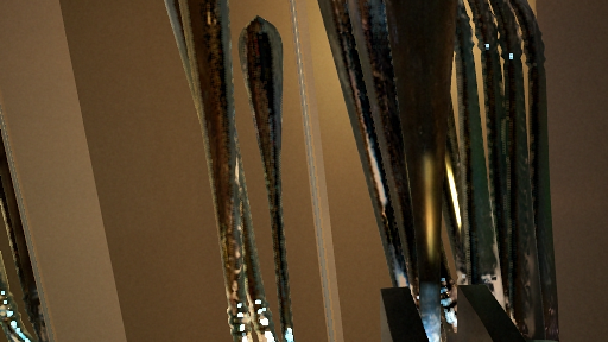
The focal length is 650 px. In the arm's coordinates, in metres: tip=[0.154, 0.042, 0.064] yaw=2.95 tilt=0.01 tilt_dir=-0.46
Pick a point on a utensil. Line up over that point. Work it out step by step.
Utensil: pixel (496, 94)
Going straight down, the gripper lands at: (429, 311)
Error right in the image ≈ 0.021 m
Error up in the image ≈ 0.055 m
Image right, in the arm's axes = (cos(yaw), sin(yaw)) = (cos(2.95), sin(2.95)) = (-0.982, 0.190)
Image up, in the arm's axes = (-sin(yaw), cos(yaw)) = (-0.190, -0.982)
Move = error right * image right + error up * image up = 0.021 * (-0.982, 0.190) + 0.055 * (-0.190, -0.982) = (-0.031, -0.050) m
Goal = tip + move = (0.154, 0.042) + (-0.031, -0.050) = (0.123, -0.008) m
Distance to move = sqrt((-0.031)^2 + (-0.050)^2) = 0.059 m
Already lined up (within 0.02 m)? 0.059 >= 0.02, so no
